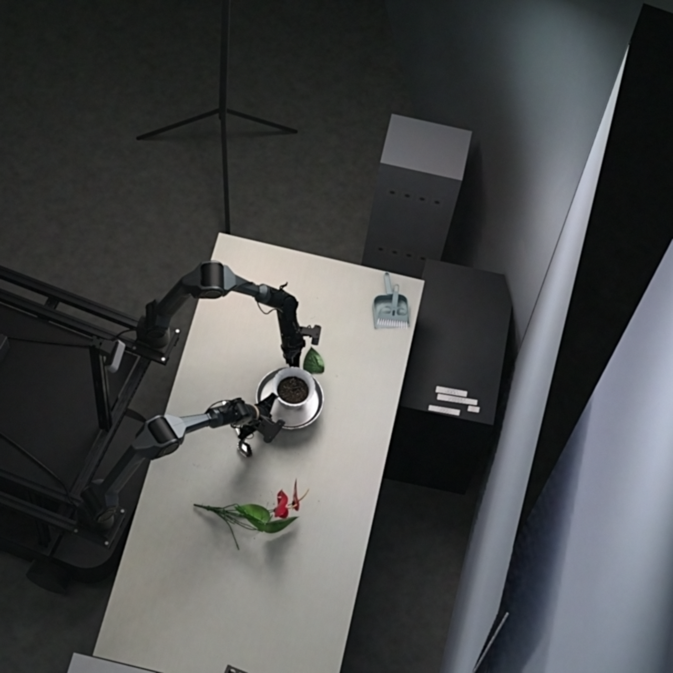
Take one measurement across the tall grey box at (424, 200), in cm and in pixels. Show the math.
Real size: about 27.1 cm
Edge pixels: (374, 189), (454, 207)
Size in pixels = sqrt((454 - 374)^2 + (207 - 189)^2) = 82 px
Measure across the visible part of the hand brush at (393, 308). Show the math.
Real size: about 13.0 cm
Edge pixels: (392, 325), (395, 283)
Size in pixels = sqrt((395 - 392)^2 + (325 - 283)^2) = 42 px
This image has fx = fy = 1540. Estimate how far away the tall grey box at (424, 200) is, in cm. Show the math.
Distance from the camera = focal length * real size / size in pixels = 1540 * 27.1 / 82 = 509.0 cm
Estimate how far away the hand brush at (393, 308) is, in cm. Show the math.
Distance from the camera = focal length * real size / size in pixels = 1540 * 13.0 / 42 = 476.7 cm
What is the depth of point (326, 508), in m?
4.407
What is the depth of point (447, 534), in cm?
520.4
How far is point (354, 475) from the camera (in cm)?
446.2
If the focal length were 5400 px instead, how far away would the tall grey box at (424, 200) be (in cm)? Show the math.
Distance from the camera = focal length * real size / size in pixels = 5400 * 27.1 / 82 = 1784.6 cm
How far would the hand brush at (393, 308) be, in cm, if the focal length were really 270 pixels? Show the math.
Distance from the camera = focal length * real size / size in pixels = 270 * 13.0 / 42 = 83.6 cm
